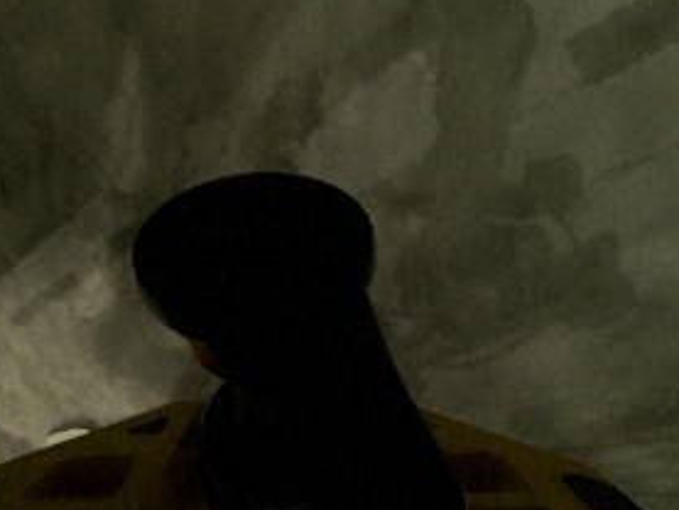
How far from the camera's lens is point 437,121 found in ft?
0.82

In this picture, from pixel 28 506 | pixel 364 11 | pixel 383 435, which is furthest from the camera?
pixel 364 11

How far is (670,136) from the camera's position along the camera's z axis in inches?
8.90

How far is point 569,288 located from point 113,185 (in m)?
0.29

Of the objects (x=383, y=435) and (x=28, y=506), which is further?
(x=28, y=506)

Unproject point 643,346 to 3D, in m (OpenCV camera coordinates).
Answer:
(0.164, 0.051, 0.293)

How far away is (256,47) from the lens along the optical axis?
25.5 cm

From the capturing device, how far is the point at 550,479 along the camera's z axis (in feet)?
0.21

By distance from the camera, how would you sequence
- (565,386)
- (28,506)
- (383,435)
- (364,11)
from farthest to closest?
(565,386) > (364,11) > (28,506) > (383,435)

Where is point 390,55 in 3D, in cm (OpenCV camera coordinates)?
(2.1, -8.8, 23.9)

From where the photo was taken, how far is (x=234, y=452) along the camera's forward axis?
6.7cm

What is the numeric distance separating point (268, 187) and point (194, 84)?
0.803ft

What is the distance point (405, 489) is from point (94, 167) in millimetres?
359

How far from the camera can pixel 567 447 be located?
362 mm

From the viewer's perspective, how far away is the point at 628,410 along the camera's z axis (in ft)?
1.06

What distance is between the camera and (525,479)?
6.4 centimetres

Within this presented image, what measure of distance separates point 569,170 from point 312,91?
126mm

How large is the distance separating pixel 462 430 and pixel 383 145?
0.677ft

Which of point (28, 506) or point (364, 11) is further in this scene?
point (364, 11)

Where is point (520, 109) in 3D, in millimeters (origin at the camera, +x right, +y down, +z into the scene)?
(78, -63, 237)

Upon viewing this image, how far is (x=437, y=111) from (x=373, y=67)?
36 millimetres

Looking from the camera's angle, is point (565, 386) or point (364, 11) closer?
point (364, 11)

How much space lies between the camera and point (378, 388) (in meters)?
0.04
